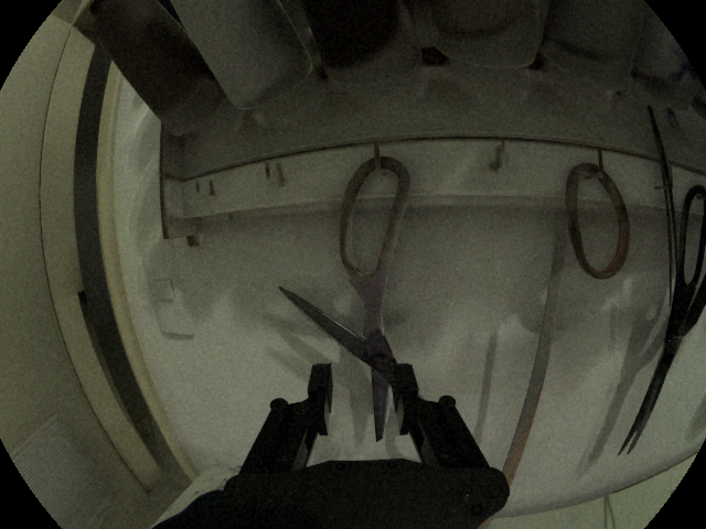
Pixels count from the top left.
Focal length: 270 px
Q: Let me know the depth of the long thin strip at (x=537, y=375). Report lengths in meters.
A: I'd say 0.141m.
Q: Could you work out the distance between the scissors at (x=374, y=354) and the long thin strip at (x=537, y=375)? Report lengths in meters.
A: Around 0.114m.
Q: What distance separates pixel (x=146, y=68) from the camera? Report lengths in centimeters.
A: About 9.5cm from the camera.
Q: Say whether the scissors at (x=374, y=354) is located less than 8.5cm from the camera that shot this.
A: No.
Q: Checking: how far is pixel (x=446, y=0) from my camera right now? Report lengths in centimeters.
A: It's roughly 7.1cm from the lens.
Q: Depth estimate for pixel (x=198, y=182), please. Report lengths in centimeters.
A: About 16.9cm from the camera.
